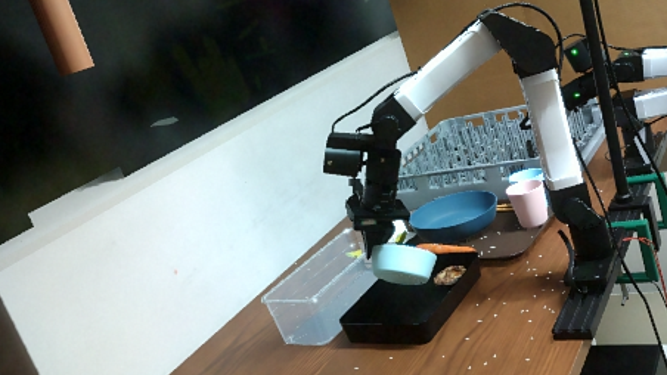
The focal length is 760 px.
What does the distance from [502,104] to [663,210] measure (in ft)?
2.901

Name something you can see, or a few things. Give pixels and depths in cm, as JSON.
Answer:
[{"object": "pink cup", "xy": [530, 217], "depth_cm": 156.5}, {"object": "blue plate", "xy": [446, 213], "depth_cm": 178.6}]

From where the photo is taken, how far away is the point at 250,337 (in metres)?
1.535

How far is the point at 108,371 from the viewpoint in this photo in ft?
4.520

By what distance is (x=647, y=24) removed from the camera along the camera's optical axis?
6.875 feet

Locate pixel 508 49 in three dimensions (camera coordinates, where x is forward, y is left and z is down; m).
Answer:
(1.167, -0.269, -0.212)

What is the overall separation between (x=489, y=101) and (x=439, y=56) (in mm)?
1233

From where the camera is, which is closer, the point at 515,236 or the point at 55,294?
the point at 55,294

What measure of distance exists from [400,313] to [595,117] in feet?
3.224

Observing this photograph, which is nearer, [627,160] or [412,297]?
[412,297]

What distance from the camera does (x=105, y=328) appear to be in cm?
138.4

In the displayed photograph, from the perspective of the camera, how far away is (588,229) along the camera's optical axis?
1.254 m

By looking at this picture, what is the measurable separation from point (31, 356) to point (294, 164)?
2.749 feet

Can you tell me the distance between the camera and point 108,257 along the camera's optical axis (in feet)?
4.620

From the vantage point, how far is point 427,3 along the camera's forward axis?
2.370m

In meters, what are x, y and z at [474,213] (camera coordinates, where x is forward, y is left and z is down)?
(1.755, -0.326, 0.060)

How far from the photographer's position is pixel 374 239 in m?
1.308

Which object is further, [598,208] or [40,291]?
[598,208]
